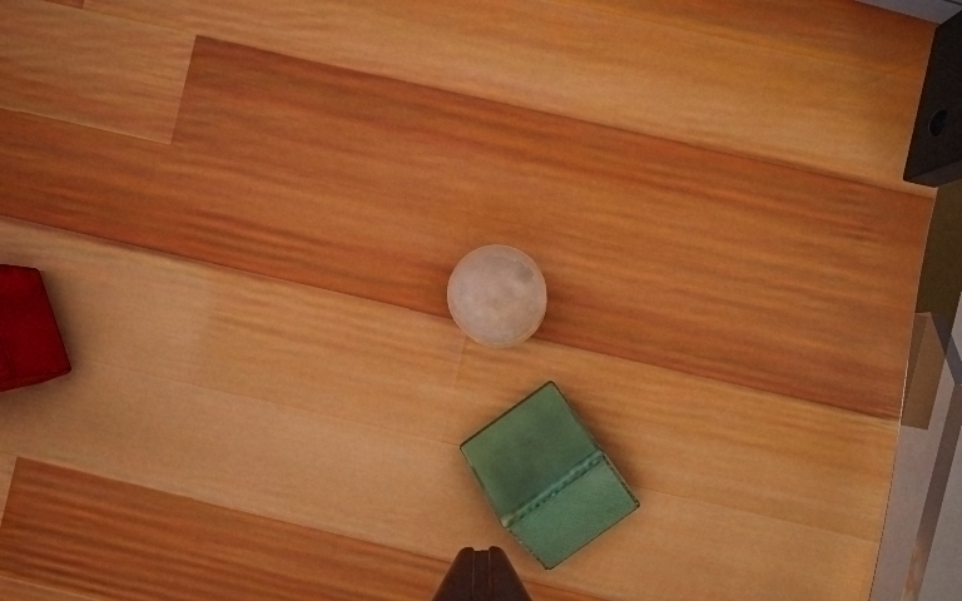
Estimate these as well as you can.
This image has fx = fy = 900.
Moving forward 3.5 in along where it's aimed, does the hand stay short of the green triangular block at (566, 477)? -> no
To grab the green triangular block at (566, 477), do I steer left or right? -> right
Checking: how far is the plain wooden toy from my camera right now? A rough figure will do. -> 7 in
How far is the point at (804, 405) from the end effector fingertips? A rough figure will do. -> 6 in
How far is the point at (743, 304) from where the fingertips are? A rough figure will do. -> 5 in
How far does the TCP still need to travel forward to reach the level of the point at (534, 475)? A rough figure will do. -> 3 in
